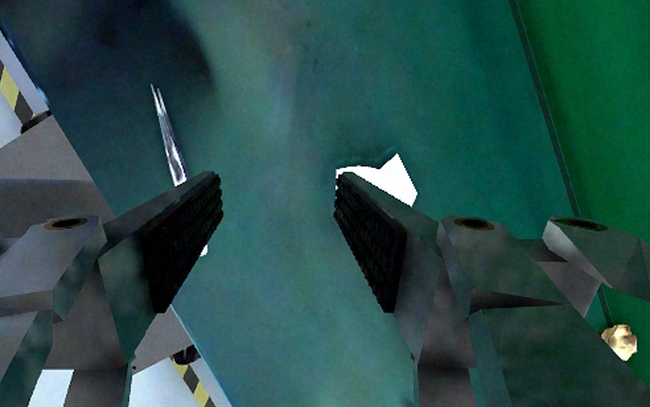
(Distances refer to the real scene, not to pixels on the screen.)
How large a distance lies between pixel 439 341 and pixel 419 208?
8.08 inches

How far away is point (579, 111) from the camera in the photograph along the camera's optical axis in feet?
0.866

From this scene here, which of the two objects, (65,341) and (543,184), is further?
(543,184)

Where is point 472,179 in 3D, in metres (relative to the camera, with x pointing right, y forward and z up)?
(0.110, 0.256, 0.014)

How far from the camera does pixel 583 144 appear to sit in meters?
0.266

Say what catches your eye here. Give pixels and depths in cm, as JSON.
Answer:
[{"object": "tweezers", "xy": [169, 143], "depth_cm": 21.3}]

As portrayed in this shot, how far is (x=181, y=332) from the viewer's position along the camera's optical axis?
596mm

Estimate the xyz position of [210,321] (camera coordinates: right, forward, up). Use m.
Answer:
(-0.101, 0.232, -0.104)

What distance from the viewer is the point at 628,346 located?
269 mm

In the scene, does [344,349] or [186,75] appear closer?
[186,75]

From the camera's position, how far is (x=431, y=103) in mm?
248

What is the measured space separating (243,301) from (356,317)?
0.319 feet

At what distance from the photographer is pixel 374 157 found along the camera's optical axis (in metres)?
0.244

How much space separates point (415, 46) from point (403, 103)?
1.51 inches

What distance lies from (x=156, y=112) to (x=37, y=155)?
558mm

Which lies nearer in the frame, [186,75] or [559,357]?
[559,357]

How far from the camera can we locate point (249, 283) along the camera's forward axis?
0.235 meters

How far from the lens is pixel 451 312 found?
0.170 feet
